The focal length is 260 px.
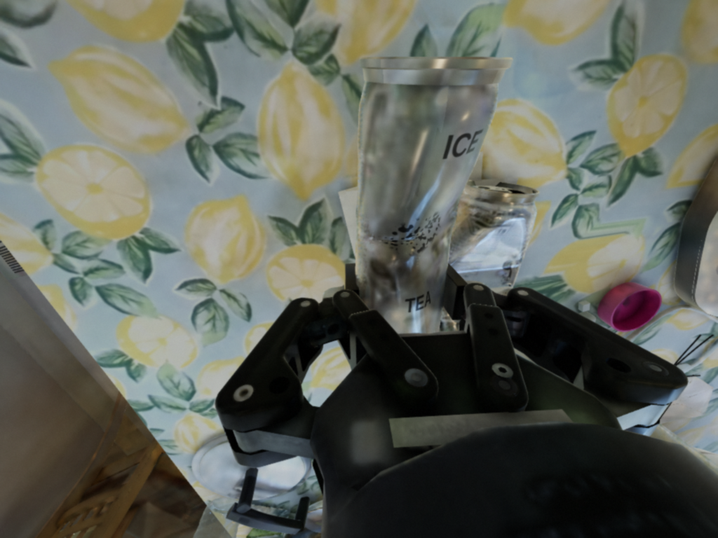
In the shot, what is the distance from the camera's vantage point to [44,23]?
0.539 ft

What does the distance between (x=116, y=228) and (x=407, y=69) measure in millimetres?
267

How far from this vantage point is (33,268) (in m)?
0.229

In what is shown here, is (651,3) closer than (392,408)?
No

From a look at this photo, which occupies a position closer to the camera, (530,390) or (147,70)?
(530,390)

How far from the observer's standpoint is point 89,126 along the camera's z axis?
189 millimetres

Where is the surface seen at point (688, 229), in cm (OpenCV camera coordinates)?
(33.3, -4.0, 25.8)

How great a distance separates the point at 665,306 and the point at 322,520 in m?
0.460

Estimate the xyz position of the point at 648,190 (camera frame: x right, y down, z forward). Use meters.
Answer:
(0.281, -0.076, 0.247)

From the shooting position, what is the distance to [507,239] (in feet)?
0.656

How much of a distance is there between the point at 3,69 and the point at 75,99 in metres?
0.041

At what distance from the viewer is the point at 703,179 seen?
0.247 metres

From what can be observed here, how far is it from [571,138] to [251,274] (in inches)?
12.33

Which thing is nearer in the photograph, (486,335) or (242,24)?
(486,335)

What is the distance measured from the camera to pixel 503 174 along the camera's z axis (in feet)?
0.751

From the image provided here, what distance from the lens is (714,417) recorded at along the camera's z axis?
1.388 feet

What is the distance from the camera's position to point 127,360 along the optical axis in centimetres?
27.8
